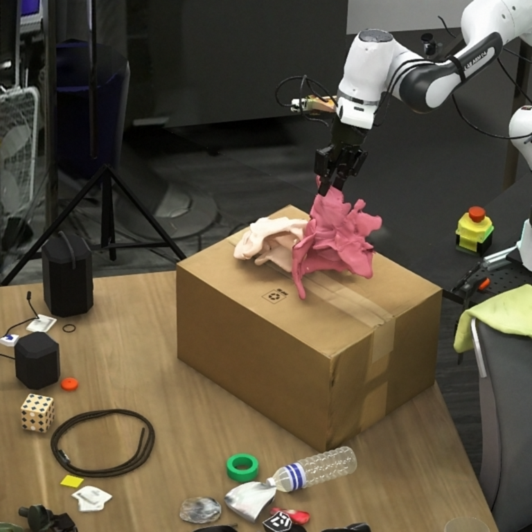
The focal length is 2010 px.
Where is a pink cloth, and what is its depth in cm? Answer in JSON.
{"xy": [329, 232], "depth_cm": 417.4}
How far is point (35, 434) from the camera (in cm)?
428.4
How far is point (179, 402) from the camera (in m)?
4.38
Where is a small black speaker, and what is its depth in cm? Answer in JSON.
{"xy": [41, 346], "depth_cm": 437.7}
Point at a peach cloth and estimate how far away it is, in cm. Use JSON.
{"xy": [264, 231], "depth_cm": 430.1}
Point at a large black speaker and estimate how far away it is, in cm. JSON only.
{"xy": [62, 265], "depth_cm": 454.5}
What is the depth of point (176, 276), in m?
4.38
